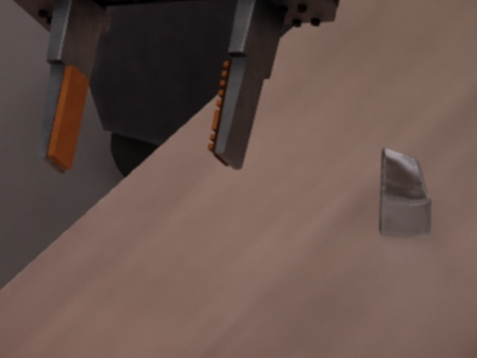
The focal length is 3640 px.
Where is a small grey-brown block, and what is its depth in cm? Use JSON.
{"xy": [403, 216], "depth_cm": 174.1}
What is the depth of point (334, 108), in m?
1.84
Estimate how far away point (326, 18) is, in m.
1.39
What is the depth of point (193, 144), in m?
1.82
